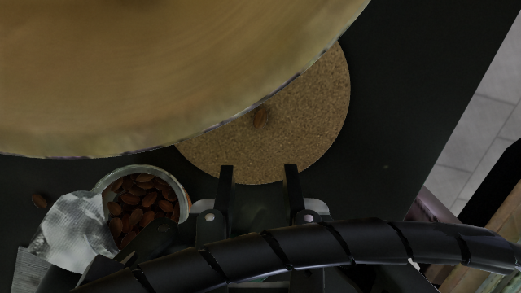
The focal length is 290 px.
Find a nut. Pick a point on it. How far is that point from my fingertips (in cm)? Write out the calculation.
Where the fingertips would meet: at (259, 177), depth ≈ 17.2 cm
Nut: at (259, 116), depth ≈ 27.0 cm
Forward = object depth − fingertip depth = 27.0 − 17.2 = 9.8 cm
Right of the fingertips ≈ -0.1 cm
Down from the fingertips ≈ -4.7 cm
Total distance = √(forward² + right² + down²) = √(9.8² + (-0.1)² + (-4.7)²) = 10.9 cm
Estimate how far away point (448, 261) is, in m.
0.075
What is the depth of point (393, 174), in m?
0.323
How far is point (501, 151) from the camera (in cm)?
118.0
